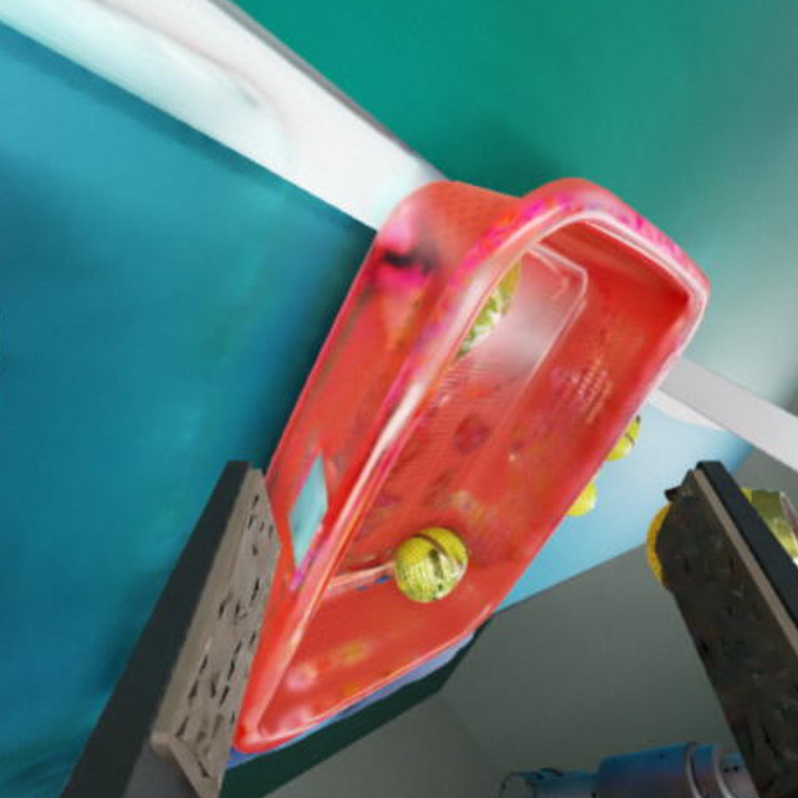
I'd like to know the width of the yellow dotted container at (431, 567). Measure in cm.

My estimate is 7.0 cm.

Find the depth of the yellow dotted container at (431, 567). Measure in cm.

The yellow dotted container at (431, 567) sits about 40.5 cm away.

